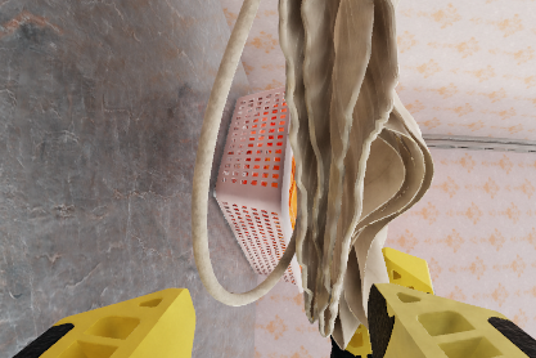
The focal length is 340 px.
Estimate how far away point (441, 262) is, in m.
0.774
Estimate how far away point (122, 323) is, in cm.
7.1
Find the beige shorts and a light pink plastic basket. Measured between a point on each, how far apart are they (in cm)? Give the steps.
Beige shorts: at (341, 92), depth ≈ 9.8 cm
Light pink plastic basket: at (238, 195), depth ≈ 43.0 cm
Offset in the image plane ≈ 9.2 cm
Depth offset = 43.0 - 9.8 = 33.2 cm
Total distance = √(offset in the image plane² + depth offset²) = √(9.2² + 33.2²) = 34.5 cm
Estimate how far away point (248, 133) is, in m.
0.485
